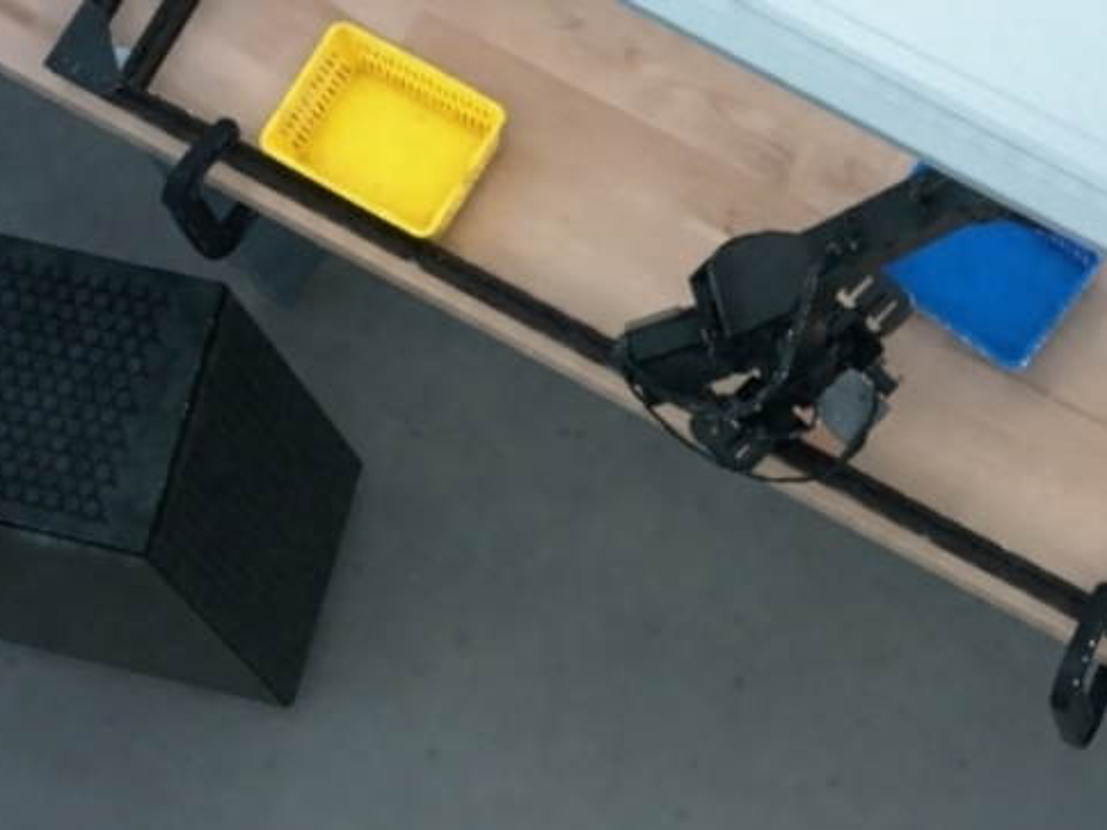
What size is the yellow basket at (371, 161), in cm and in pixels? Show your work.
True size: about 15.2 cm
Edge pixels: (297, 81), (475, 180)
Size in the image = sqrt((475 - 297)^2 + (180 - 81)^2) = 204 px
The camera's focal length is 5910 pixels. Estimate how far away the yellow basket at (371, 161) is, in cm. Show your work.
Distance from the camera = focal length * true size / size in the image = 5910 * 15.2 / 204 = 440.4 cm
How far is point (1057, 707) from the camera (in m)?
4.19
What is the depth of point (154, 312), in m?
4.70
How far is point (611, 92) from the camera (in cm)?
440.2
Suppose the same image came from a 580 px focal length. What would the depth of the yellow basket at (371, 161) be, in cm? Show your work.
Distance from the camera = focal length * true size / size in the image = 580 * 15.2 / 204 = 43.2 cm
